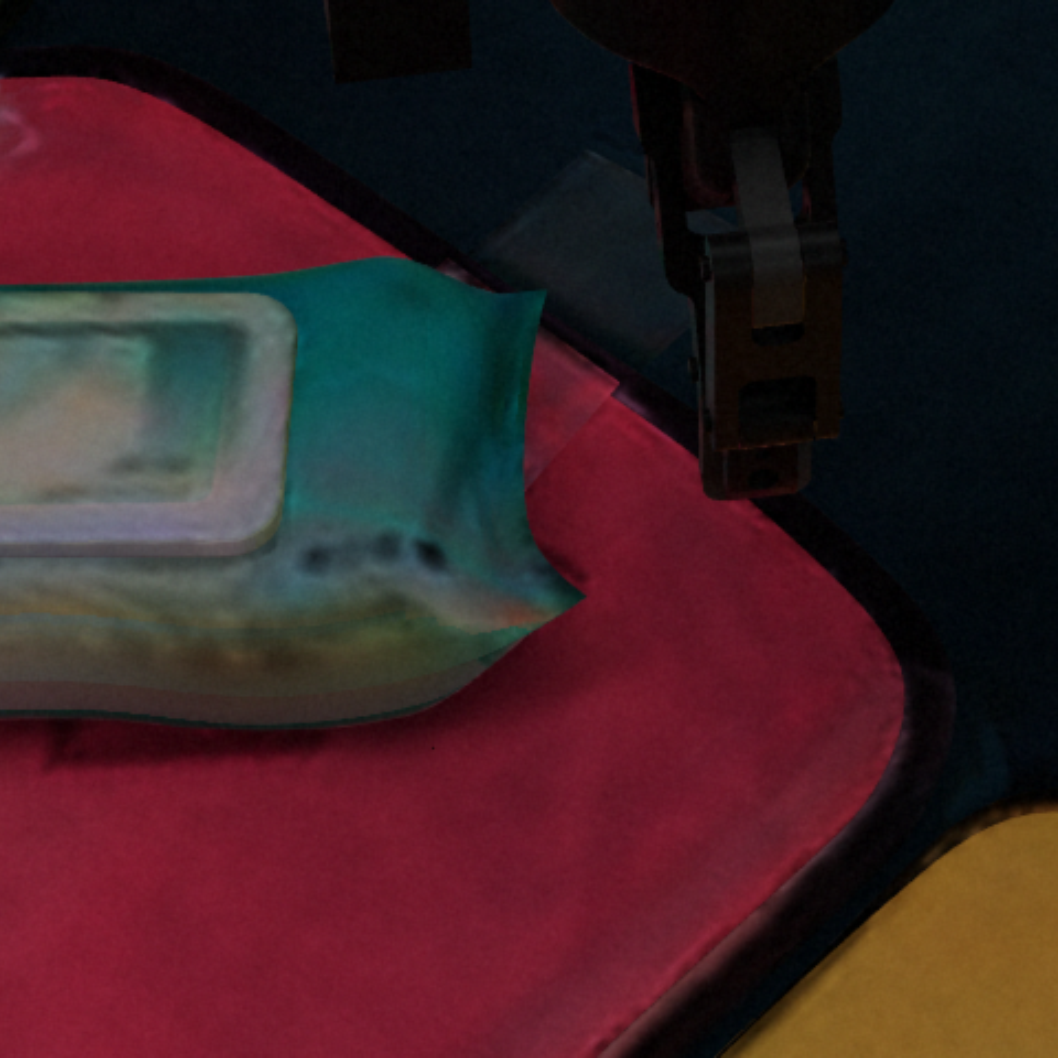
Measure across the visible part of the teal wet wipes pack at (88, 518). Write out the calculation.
Real size: about 9.4 cm
Endpoints: (74, 282), (100, 720)
Apparent size = sqrt((100 - 74)^2 + (720 - 282)^2) = 439 px
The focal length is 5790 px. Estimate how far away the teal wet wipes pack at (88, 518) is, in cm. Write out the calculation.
Distance from the camera = focal length * real size / apparent size = 5790 * 9.4 / 439 = 124.0 cm
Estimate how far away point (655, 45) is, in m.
1.068
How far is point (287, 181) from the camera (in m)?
1.298
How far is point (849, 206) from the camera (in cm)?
129.0
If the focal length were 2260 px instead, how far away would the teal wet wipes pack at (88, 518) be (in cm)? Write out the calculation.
Distance from the camera = focal length * real size / apparent size = 2260 * 9.4 / 439 = 48.4 cm
